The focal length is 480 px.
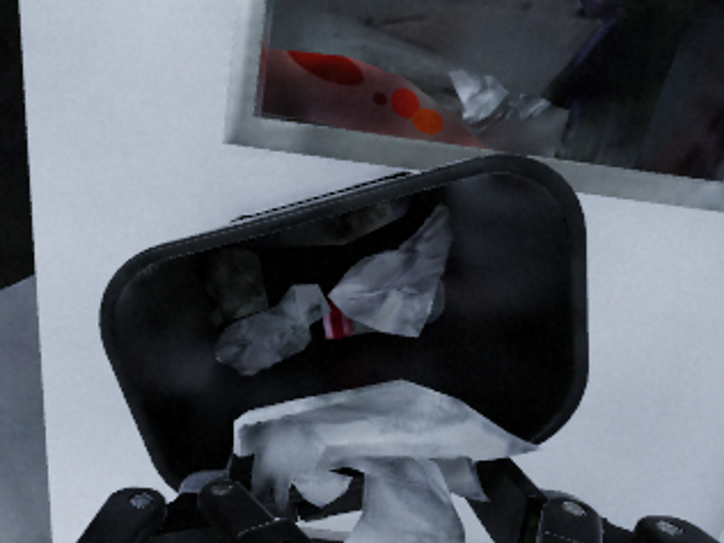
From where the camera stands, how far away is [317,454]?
0.419ft

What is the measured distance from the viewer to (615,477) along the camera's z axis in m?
0.436

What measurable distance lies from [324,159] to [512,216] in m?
0.146

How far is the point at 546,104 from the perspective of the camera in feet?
1.713

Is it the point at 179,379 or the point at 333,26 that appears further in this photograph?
the point at 333,26

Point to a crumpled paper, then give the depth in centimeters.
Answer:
(335,431), 13.0 centimeters

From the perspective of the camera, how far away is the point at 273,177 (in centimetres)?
33.7

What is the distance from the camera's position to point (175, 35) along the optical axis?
12.23 inches

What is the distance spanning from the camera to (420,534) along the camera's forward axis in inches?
5.05

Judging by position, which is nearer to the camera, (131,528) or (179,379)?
(131,528)

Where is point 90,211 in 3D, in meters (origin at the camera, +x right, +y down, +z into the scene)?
(-0.195, -0.040, 0.317)

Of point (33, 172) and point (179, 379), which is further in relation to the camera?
point (33, 172)

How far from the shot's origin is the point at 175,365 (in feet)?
0.779

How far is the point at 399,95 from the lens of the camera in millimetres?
514

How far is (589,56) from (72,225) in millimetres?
673

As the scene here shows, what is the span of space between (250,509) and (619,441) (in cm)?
41.2

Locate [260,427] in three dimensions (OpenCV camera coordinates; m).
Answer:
(-0.032, 0.047, 0.132)

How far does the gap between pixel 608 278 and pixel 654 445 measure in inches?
6.19
